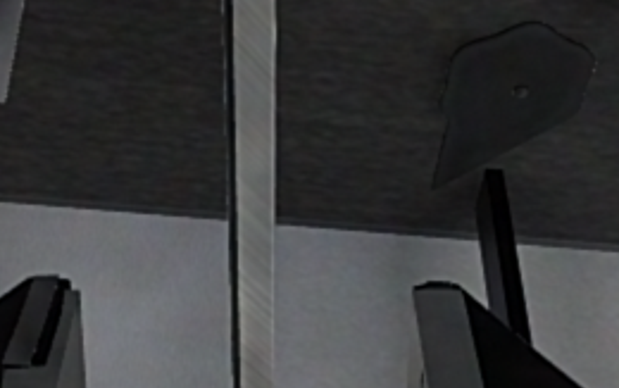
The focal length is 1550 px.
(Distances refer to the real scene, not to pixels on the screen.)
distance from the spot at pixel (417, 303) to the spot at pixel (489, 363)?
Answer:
14 millimetres
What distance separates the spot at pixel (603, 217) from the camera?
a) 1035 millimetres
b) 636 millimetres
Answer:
b
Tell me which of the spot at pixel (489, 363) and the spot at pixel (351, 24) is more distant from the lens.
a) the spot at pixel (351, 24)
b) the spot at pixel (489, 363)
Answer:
a
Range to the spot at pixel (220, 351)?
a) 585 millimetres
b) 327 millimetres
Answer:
a
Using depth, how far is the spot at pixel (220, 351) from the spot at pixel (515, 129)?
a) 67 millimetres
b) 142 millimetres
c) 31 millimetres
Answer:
b
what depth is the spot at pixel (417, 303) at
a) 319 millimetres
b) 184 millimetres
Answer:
b
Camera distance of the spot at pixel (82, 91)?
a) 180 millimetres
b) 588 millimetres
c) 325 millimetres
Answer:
b
